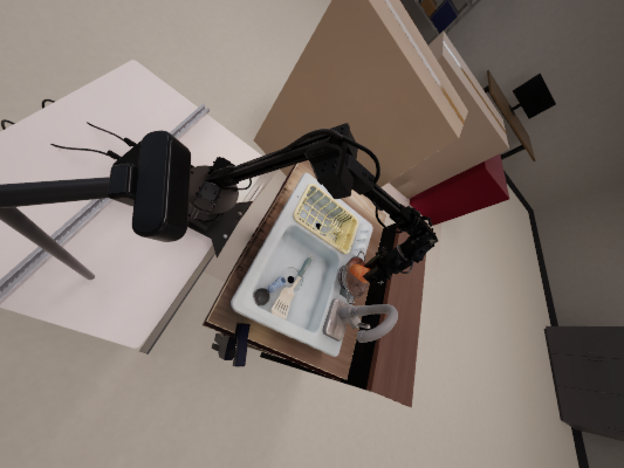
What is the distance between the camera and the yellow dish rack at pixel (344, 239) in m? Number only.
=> 0.632
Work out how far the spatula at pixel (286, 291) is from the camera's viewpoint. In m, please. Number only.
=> 0.569
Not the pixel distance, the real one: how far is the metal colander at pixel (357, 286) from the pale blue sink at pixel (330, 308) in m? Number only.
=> 0.105
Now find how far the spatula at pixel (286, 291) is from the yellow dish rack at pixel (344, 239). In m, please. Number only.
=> 0.206
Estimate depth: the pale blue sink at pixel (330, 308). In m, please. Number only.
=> 0.545
